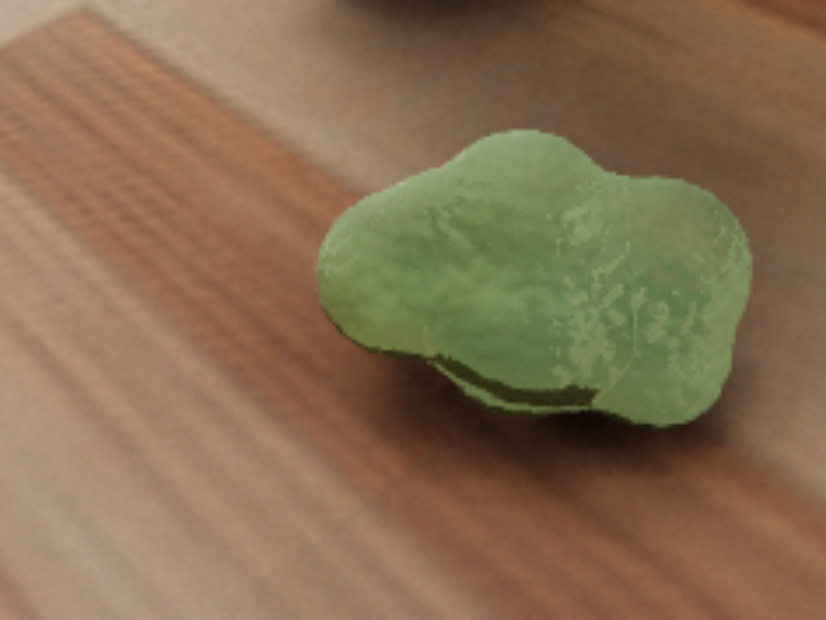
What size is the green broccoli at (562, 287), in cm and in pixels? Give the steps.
True size ~ 3.8 cm
Endpoints: (343, 210), (731, 347)
Apparent size = sqrt((731 - 343)**2 + (347 - 210)**2) = 411 px
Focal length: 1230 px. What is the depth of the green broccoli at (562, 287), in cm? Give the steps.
Distance from the camera = focal length * true size / apparent size = 1230 * 3.8 / 411 = 11.4 cm
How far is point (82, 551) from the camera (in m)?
0.122
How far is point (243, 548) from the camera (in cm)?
11.9
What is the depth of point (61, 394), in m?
0.138
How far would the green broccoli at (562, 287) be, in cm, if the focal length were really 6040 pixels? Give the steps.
Distance from the camera = focal length * true size / apparent size = 6040 * 3.8 / 411 = 55.8 cm
